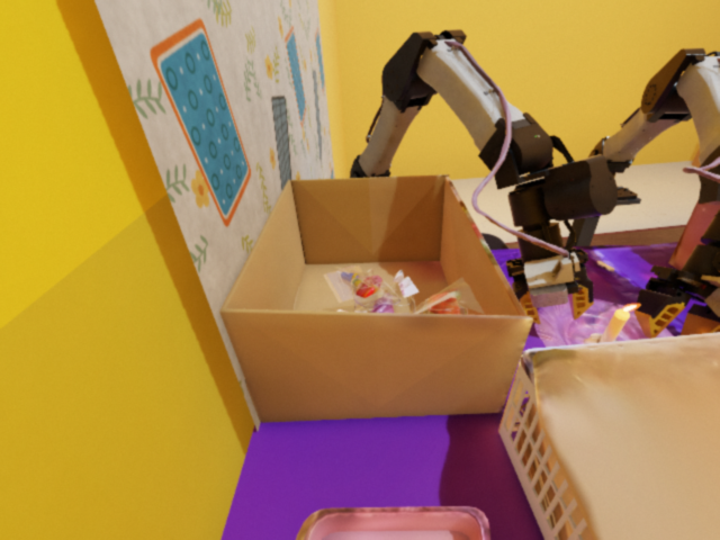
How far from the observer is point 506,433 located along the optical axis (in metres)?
0.414

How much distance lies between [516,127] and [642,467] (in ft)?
1.319

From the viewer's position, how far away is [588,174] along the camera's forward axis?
0.419 m

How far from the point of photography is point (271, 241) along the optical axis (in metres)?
0.529

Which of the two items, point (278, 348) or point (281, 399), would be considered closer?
point (278, 348)

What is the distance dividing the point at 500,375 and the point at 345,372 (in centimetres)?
17.5

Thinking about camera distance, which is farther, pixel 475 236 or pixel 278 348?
pixel 475 236

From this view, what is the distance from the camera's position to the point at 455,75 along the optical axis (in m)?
0.524

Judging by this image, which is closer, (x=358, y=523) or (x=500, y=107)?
(x=358, y=523)

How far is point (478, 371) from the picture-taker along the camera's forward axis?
0.403 m

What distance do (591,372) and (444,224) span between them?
40.3 cm

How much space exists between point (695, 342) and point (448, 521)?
12.08 inches

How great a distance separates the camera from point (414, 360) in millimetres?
392

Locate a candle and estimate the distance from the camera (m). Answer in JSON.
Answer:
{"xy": [609, 336], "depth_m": 0.515}

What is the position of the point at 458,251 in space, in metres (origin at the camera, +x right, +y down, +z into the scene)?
(0.163, -0.031, 0.594)

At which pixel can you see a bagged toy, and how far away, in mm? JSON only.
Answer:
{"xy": [377, 293], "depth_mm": 533}

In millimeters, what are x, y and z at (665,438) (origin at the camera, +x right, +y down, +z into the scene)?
(235, 129, 276)

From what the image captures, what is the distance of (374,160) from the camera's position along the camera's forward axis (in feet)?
2.550

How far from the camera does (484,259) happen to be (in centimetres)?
46.0
